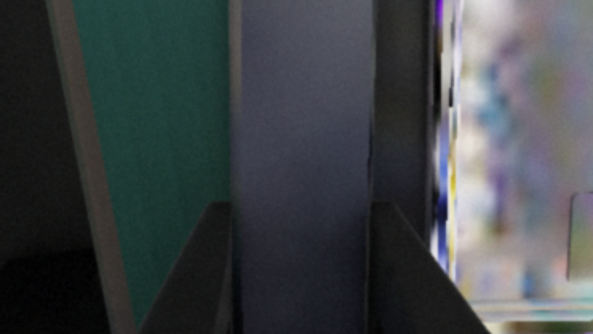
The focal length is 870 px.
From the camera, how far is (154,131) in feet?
0.494

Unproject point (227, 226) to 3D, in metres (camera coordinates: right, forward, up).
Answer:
(-0.008, 0.105, -0.007)

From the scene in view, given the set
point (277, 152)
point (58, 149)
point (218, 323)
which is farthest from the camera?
point (58, 149)

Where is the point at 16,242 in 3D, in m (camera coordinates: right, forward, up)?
(-0.213, 0.655, -0.057)

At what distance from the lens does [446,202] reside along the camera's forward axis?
0.113 metres

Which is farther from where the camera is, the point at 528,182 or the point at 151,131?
the point at 151,131

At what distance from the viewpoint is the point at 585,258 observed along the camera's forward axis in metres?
0.119

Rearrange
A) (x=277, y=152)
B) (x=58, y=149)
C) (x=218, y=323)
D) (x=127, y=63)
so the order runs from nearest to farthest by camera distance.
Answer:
1. (x=218, y=323)
2. (x=277, y=152)
3. (x=127, y=63)
4. (x=58, y=149)

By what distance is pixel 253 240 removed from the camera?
0.111m

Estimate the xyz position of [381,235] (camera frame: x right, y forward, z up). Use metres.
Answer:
(0.010, 0.103, -0.008)

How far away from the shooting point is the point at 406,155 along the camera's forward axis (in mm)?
119

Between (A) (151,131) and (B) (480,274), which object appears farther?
(A) (151,131)

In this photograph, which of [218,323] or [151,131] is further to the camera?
[151,131]

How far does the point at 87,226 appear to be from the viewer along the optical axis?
2.147 ft

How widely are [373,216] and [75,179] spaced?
1.854 ft

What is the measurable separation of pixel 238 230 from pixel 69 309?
1.499 ft

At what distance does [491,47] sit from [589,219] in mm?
27

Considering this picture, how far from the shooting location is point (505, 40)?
113mm

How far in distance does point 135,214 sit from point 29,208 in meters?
0.525

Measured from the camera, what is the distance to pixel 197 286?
9.1cm

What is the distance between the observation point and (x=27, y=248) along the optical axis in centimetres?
65.7

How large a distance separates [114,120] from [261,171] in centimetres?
5.0
